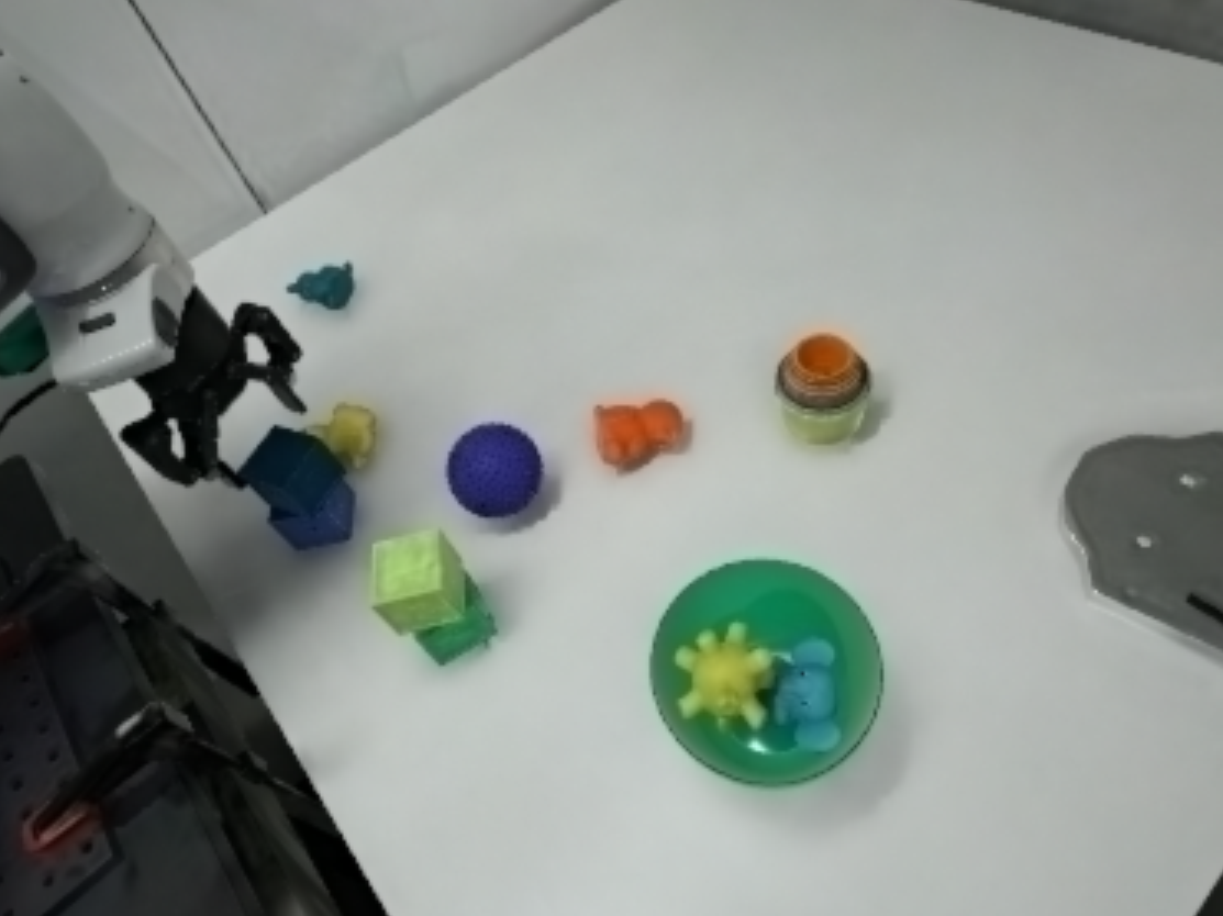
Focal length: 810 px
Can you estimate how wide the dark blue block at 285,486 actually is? Around 7.5 centimetres.
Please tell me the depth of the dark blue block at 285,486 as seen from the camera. Around 67.1 centimetres.
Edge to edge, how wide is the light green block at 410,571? Around 7.5 centimetres.
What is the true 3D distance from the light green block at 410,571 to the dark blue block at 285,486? Around 15.5 centimetres.
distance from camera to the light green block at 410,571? Around 59.7 centimetres.
